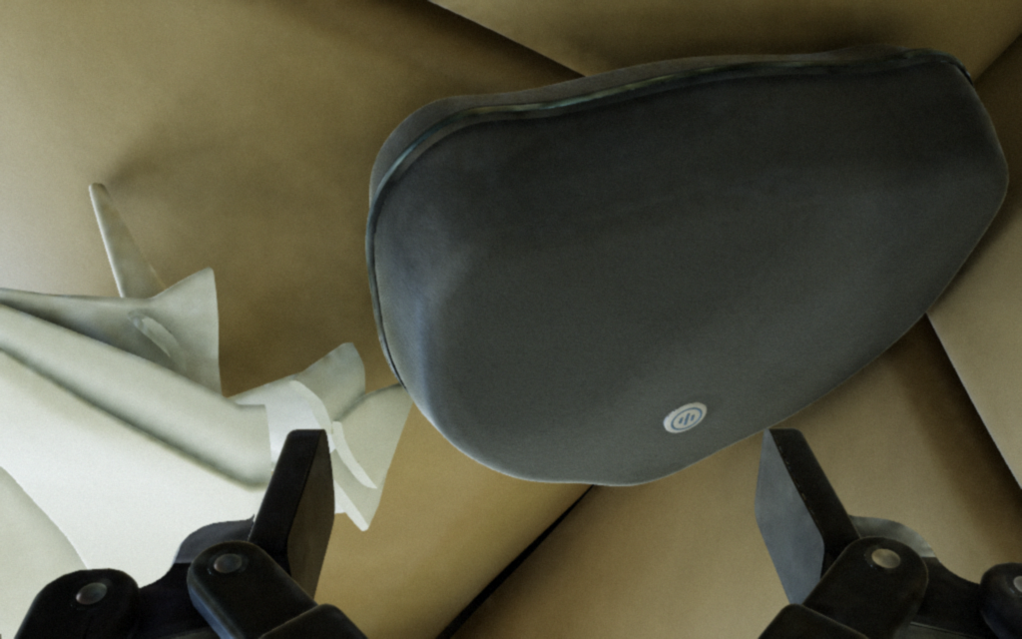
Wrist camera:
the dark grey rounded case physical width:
10.2in.
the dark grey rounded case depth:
12.9in.
